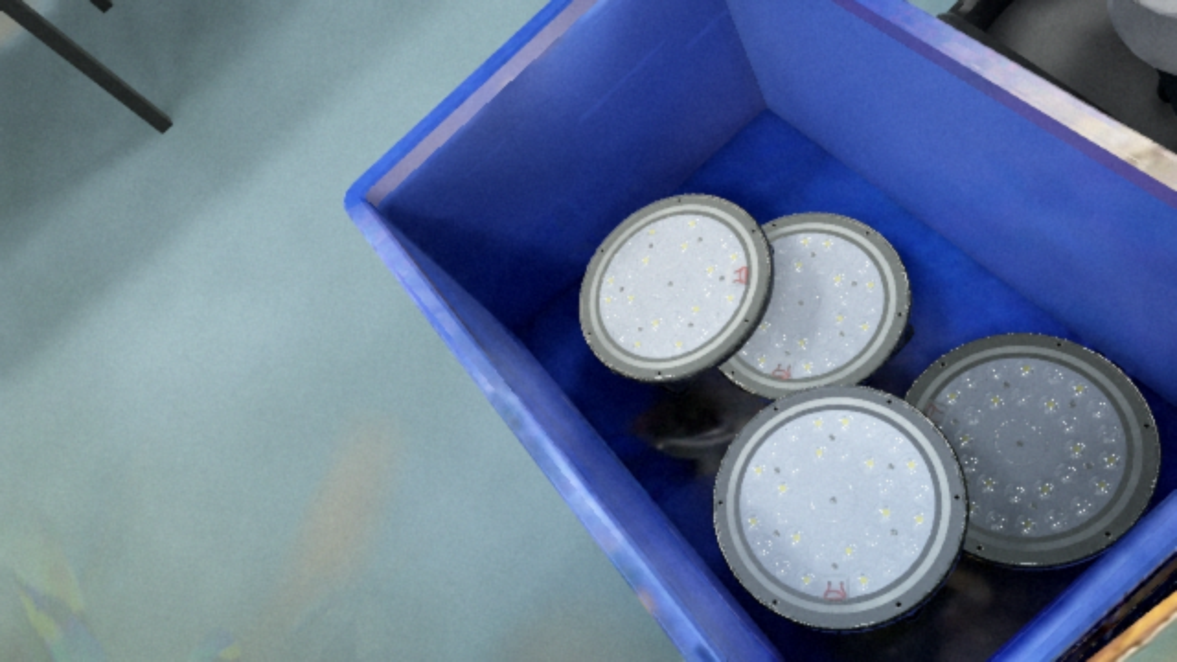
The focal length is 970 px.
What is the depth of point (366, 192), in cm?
85.6
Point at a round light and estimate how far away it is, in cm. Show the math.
Location: (839, 467)
Opposite edges: (712, 508), (970, 508)
Apparent size = 970 - 712 = 258 px
True size: about 20.2 cm
Depth = focal length * true size / apparent size = 970 * 20.2 / 258 = 75.9 cm
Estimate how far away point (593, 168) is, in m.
1.004
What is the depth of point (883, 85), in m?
0.805
